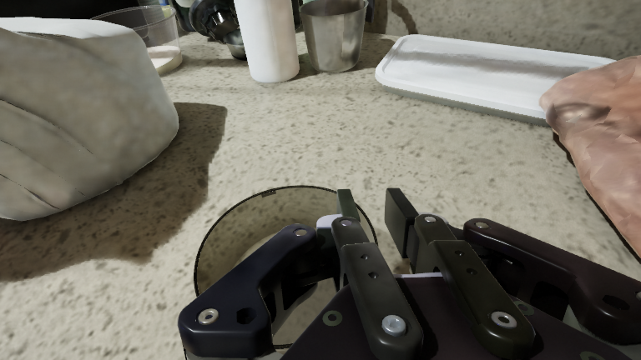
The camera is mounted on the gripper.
In the plane at right angles to the fingers, the tool must move to align with the white plastic tray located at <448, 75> by fourteen centimetres to the right and six centimetres up.
The steel cup lies at roughly forty-one centimetres from the camera.
To line the gripper up with the white cylinder located at <270, 58> in its own frame, it must move eight centimetres up.
The left/right displacement of the spot at pixel <631, 178> relative to the tool tip is eighteen centimetres to the right.
The forward offset of the white cylinder located at <270, 58> from the gripper's fingertips along the tool axis is twenty-eight centimetres.
Measured from the fingertips, the spot at pixel <105, 242> is twenty-one centimetres away.
From the hand's current position, the white cylinder located at <270, 58> is to the left.
For the fingertips to be even with the white plastic tray, the arm must advance twenty-three centimetres.
